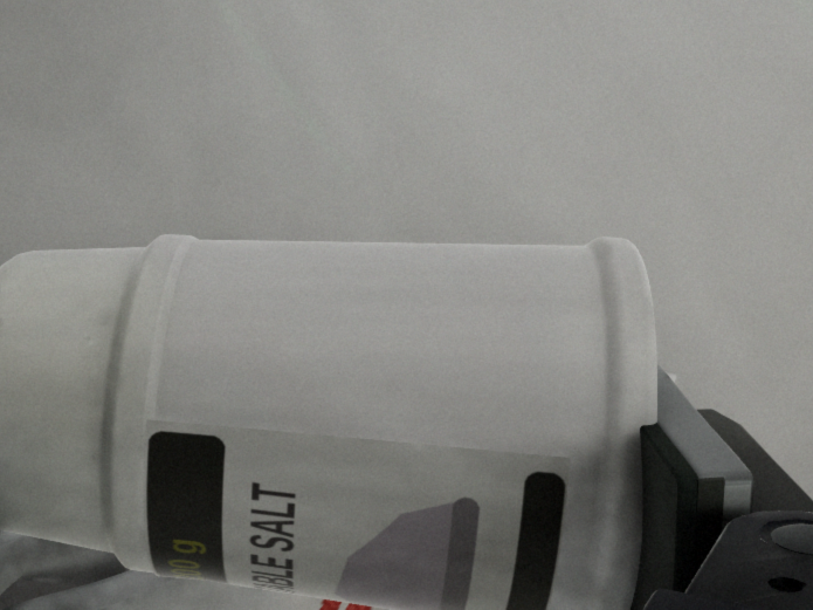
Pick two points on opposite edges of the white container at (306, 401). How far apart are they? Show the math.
True span ≈ 3.7 cm
Endpoints: (306, 595), (307, 241)
Apparent span = √((307 - 306)² + (595 - 241)²) = 354 px
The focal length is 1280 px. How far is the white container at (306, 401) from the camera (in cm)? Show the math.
Depth = focal length · true span / apparent span = 1280 · 3.7 / 354 = 13.4 cm
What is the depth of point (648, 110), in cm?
25.6
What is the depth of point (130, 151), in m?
0.243
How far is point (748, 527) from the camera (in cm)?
10.0
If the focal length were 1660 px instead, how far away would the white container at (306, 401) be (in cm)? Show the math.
Depth = focal length · true span / apparent span = 1660 · 3.7 / 354 = 17.4 cm
